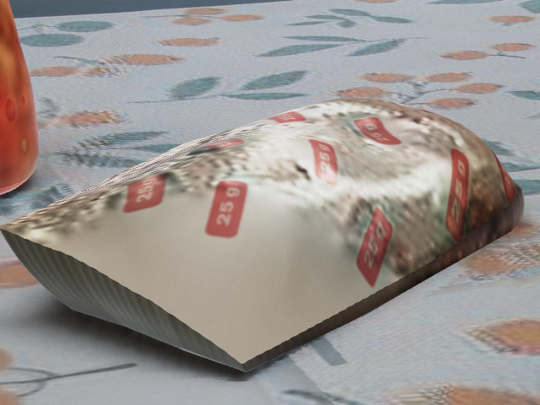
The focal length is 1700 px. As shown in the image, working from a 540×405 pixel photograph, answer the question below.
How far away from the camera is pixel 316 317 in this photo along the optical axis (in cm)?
43.1

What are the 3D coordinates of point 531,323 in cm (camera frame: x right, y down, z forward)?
(6.7, 3.1, 43.8)

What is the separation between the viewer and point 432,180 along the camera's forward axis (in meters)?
0.490

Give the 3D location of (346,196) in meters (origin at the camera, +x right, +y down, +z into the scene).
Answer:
(0.021, -0.002, 0.463)

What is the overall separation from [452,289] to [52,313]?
0.356ft

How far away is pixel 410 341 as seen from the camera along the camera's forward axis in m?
0.428

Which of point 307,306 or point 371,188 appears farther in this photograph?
point 371,188

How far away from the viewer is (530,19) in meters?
0.875

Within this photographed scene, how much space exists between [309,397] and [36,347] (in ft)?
0.255

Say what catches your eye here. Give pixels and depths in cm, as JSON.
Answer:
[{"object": "gold snack package", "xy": [217, 272], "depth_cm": 42.1}]

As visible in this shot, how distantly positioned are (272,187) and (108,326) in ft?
0.185

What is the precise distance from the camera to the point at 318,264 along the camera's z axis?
1.450 feet

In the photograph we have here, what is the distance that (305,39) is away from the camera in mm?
840

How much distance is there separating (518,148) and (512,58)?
16.9cm

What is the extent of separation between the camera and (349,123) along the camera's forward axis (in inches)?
20.02

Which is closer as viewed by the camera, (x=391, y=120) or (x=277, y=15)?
(x=391, y=120)

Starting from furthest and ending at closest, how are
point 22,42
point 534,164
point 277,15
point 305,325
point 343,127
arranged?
point 277,15 → point 22,42 → point 534,164 → point 343,127 → point 305,325

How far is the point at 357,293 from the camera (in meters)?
0.448
